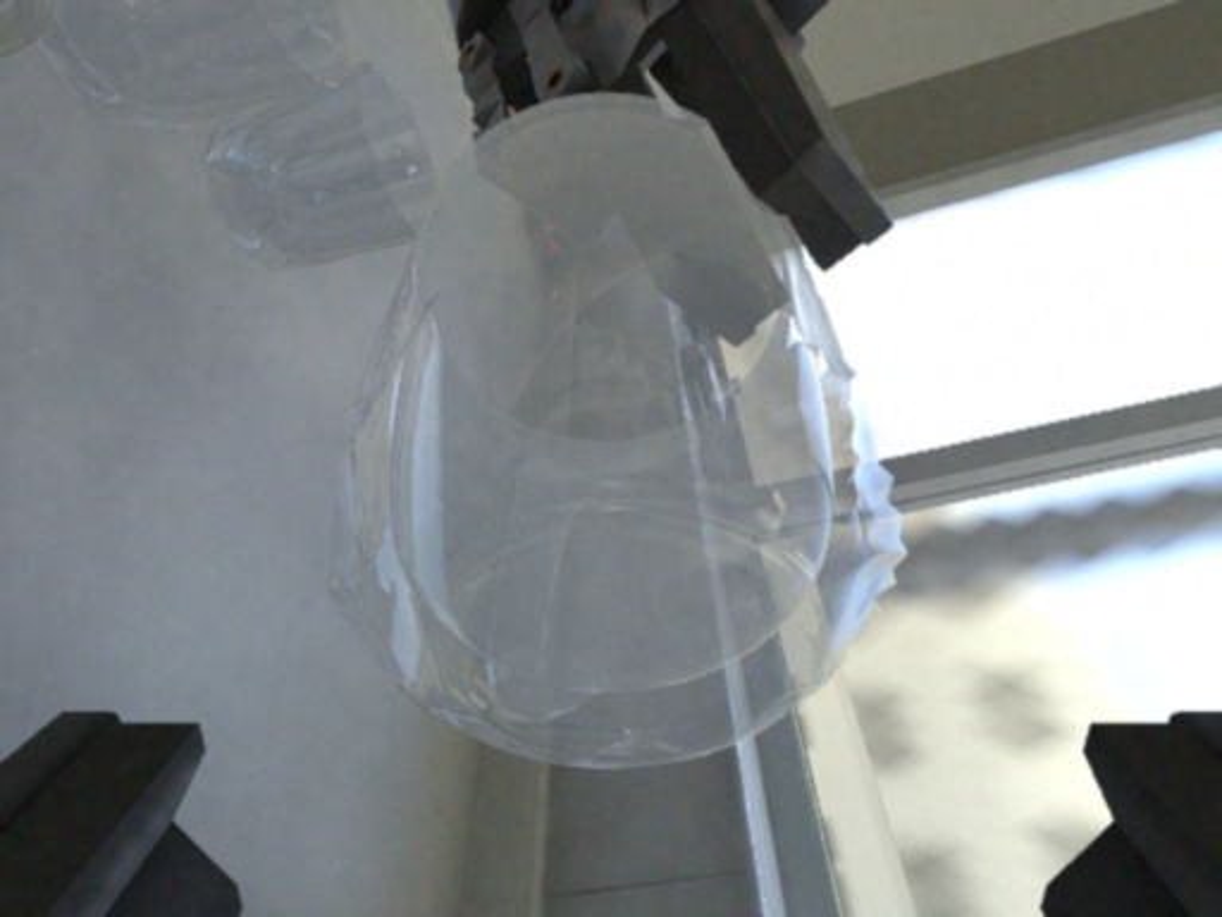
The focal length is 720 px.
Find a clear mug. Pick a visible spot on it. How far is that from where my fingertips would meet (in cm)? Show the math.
Where the fingertips would meet: pixel (638, 723), depth ≈ 7.7 cm
Clear mug: pixel (619, 378), depth ≈ 6.4 cm
Forward = object depth − fingertip depth = 6.4 − 7.7 = -1.3 cm
Right of the fingertips ≈ -0.2 cm
Down from the fingertips ≈ -3.5 cm
Straight-line distance = √(forward² + right² + down²) = √((-1.3)² + (-0.2)² + (-3.5)²) = 3.7 cm
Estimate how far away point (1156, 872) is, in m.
0.060
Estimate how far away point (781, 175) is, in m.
0.100
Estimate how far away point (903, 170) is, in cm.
140.5
